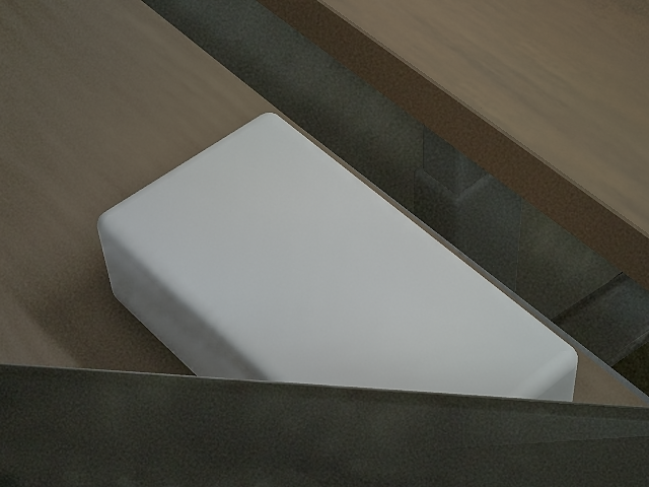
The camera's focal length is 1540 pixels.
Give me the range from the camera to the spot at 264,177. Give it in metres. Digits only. 0.498
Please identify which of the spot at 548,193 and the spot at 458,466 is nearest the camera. spot at 458,466
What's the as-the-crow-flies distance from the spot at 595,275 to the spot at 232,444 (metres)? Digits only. 1.242
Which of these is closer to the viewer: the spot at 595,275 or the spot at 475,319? spot at 475,319
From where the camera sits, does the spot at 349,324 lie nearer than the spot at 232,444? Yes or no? no
